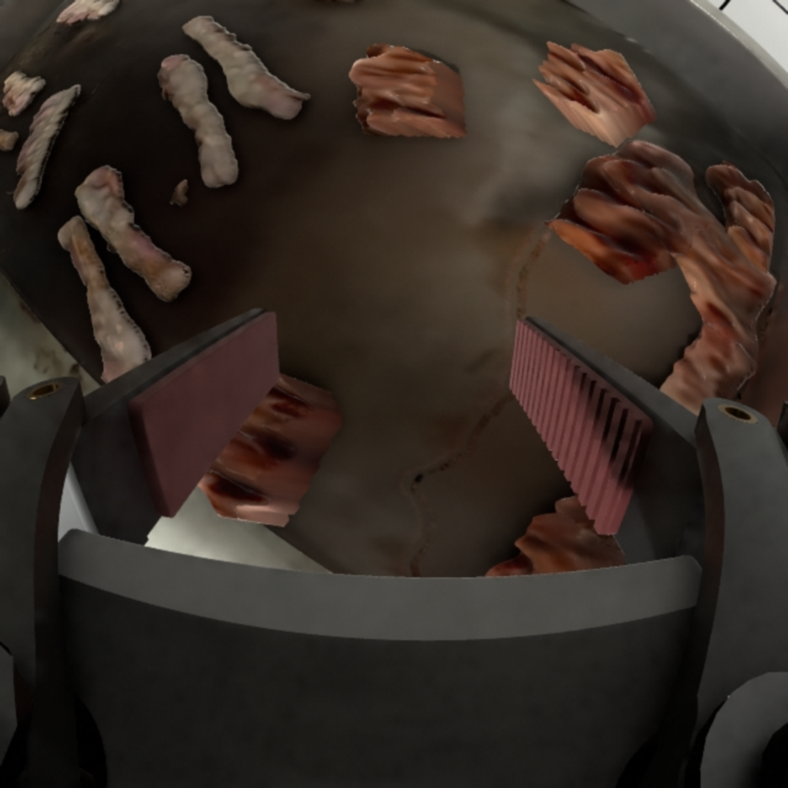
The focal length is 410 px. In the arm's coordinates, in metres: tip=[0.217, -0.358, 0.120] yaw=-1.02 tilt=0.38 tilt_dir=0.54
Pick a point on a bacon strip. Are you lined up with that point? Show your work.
Bacon strip: at (42, 147)
Where the gripper would land: (396, 364)
Offset right in the image ~ -0.319 m
Offset up in the image ~ 0.192 m
Image right, in the arm's axes = (cos(yaw), sin(yaw)) = (cos(-1.02), sin(-1.02)) = (0.523, -0.852)
Image up, in the arm's axes = (-sin(yaw), cos(yaw)) = (0.852, 0.523)
Move = offset right * image right + offset up * image up = -0.319 * (0.523, -0.852) + 0.192 * (0.852, 0.523) = (-0.003, 0.372) m
Target = tip + move = (0.217, -0.358) + (-0.003, 0.372) = (0.214, 0.014) m
Length of the move = sqrt((-0.003)**2 + 0.372**2) = 0.372 m
Lined up (within 0.02 m)? 0.372 >= 0.02, so no
